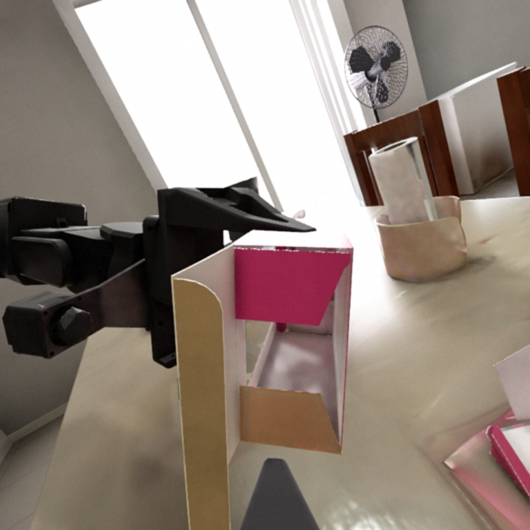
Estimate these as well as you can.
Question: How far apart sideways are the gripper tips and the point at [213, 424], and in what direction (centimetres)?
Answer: left 1.7 centimetres

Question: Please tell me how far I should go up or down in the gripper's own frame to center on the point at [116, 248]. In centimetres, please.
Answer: up 2.8 centimetres

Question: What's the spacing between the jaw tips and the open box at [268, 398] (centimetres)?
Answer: around 6.1 centimetres

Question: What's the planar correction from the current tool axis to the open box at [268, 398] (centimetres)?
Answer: left 0.1 centimetres and down 1.9 centimetres

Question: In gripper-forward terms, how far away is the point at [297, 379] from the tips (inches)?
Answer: around 4.3 inches

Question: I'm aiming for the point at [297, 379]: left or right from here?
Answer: right

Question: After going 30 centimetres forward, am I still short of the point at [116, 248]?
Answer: no

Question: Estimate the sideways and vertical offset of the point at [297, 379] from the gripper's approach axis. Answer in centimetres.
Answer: right 1.7 centimetres and down 4.3 centimetres

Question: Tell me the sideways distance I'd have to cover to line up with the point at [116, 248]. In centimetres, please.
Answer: left 10.9 centimetres

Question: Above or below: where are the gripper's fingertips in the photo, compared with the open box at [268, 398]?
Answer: below

